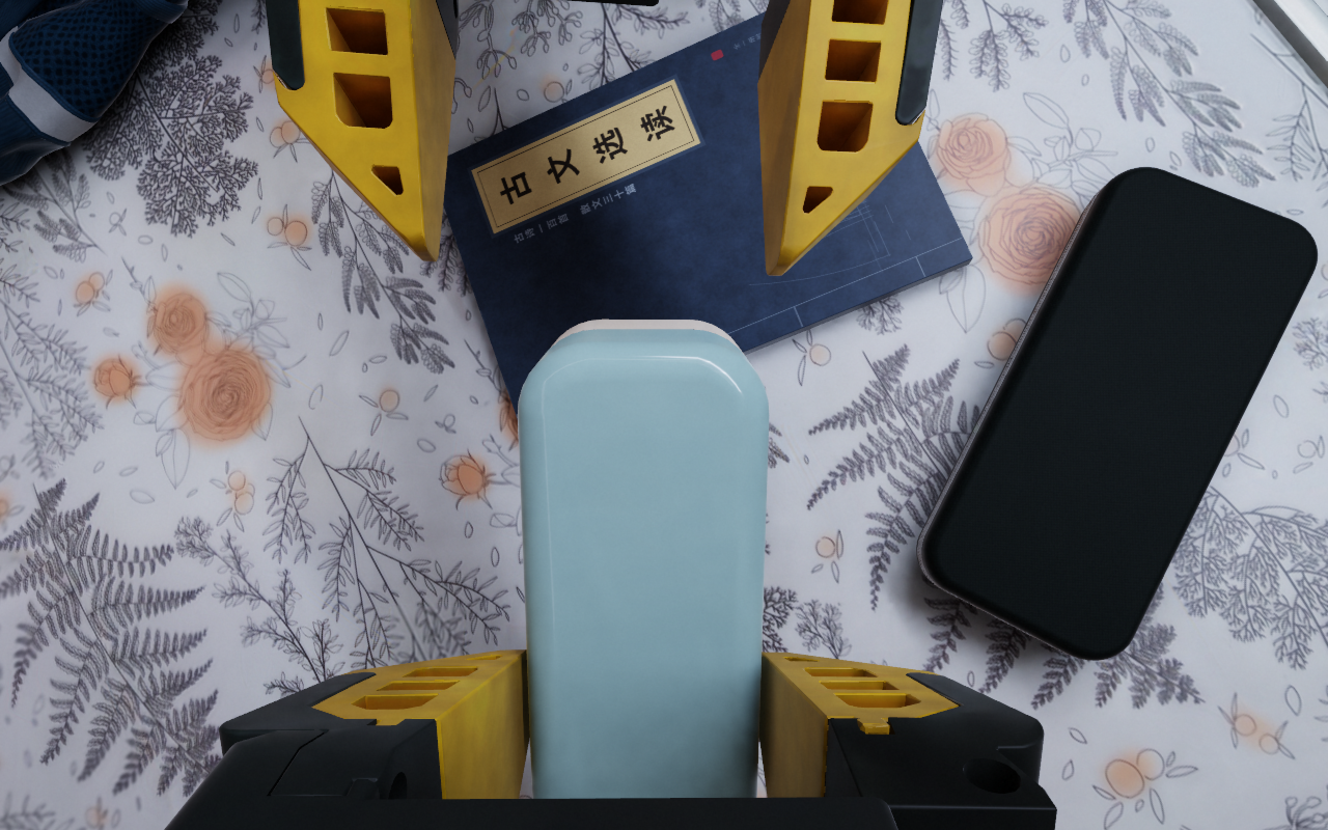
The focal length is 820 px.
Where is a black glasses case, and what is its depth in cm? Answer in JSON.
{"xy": [1165, 298], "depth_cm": 27.1}
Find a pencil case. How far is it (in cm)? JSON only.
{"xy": [599, 491], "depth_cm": 13.6}
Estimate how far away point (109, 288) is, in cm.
37.8
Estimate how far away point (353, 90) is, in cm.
15.9
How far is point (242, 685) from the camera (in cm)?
34.3
